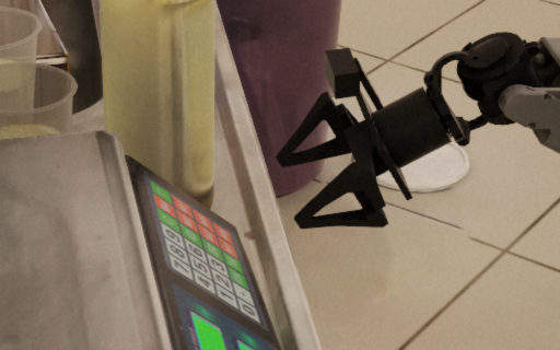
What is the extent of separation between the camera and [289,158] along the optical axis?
124.0cm

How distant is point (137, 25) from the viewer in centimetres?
83.1

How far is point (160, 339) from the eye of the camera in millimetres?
613

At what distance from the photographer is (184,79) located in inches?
33.66

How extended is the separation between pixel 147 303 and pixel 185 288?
0.07 meters

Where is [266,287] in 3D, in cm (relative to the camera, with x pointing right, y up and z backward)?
(-0.9, -7.4, -85.6)

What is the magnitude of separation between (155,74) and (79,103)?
0.53 m

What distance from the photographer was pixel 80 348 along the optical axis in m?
0.61

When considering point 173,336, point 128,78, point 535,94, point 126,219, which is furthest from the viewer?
point 535,94

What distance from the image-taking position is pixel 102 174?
749 millimetres

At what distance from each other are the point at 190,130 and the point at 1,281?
251 mm

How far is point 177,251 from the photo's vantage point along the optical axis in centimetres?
73.9

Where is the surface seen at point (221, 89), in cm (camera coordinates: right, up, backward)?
(-4.9, 7.2, -109.9)

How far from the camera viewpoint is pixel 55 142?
0.78m

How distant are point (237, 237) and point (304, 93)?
1.62m

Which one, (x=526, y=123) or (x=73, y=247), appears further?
(x=526, y=123)

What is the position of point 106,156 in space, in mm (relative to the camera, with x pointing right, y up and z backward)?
(-102, 11, -766)

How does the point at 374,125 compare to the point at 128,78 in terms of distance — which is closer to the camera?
the point at 128,78

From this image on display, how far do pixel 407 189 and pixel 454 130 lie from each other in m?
0.07

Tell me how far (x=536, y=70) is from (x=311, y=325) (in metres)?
0.50

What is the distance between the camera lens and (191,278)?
722 millimetres

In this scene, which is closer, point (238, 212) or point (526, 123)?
point (238, 212)

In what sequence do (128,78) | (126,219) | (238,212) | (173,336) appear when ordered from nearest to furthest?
(173,336) → (126,219) → (128,78) → (238,212)
